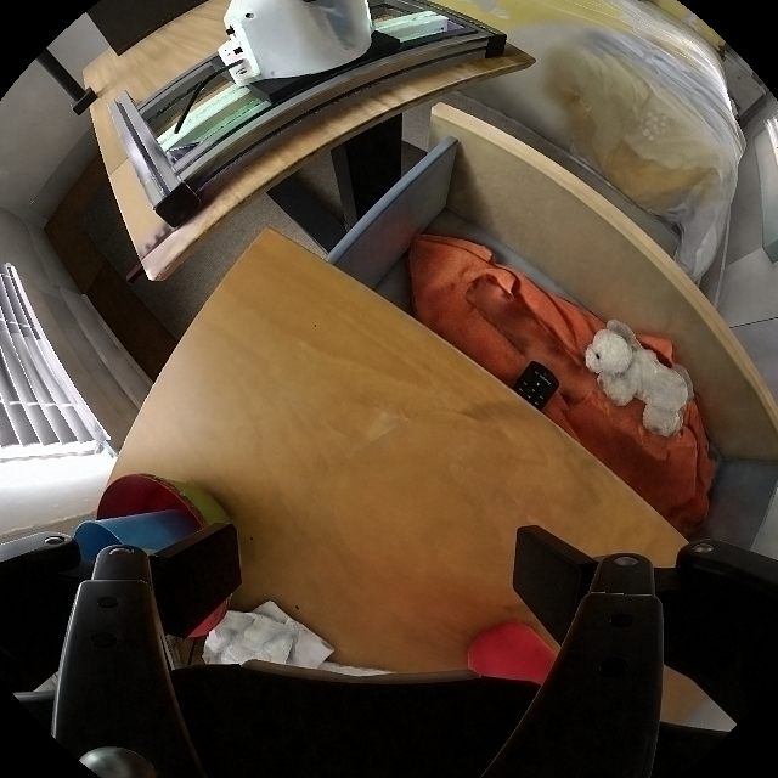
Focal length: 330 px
**The gripper tips — how far from the green bowl at (202, 503)? In cm, please.**
about 14.4 centimetres

**From the wrist camera, does the point at (501, 389) show up left or right of the gripper?**
right

**Compute the distance along the gripper's forward axis from the finger tips to the white plush toy at (644, 376). In cm, please.**
about 23.0 centimetres

**Looking at the gripper, is the point at (450, 146) off to its left or its right?**
right

**to reach the white plush toy at (644, 376) do the jaws go right? Reply YES or NO.**
YES

**Can you tell how far the point at (125, 512) is from the camera? In cm, please.**
about 19.2 centimetres

